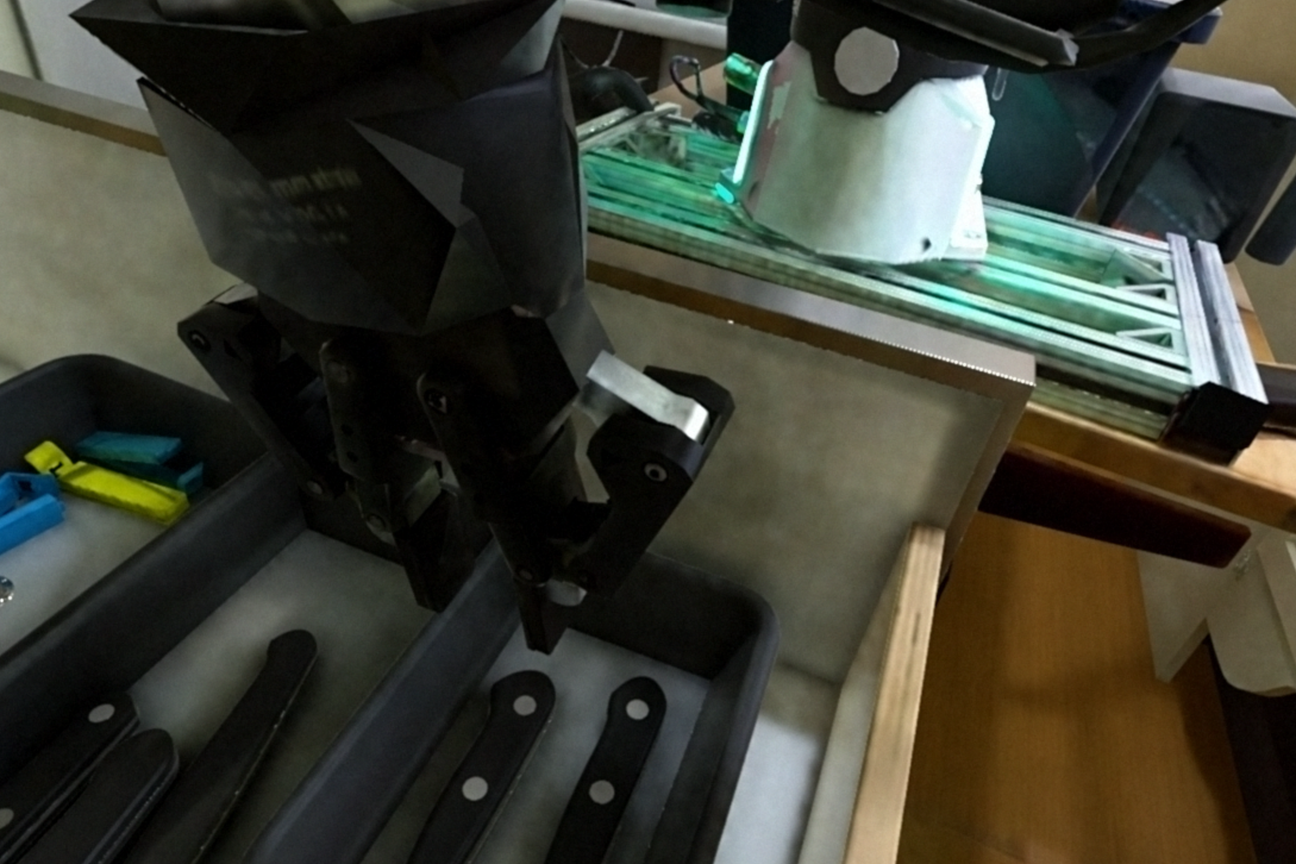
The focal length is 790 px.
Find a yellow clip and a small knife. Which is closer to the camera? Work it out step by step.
Yellow clip: pixel (106, 483), depth ≈ 34.1 cm
Small knife: pixel (245, 751), depth ≈ 25.9 cm
Comparison: 25.9 < 34.1
Closer to the camera: small knife
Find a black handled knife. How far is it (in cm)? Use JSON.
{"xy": [70, 757], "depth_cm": 24.8}
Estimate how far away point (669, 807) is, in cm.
26.7
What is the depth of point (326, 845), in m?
0.234
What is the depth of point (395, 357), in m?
0.171
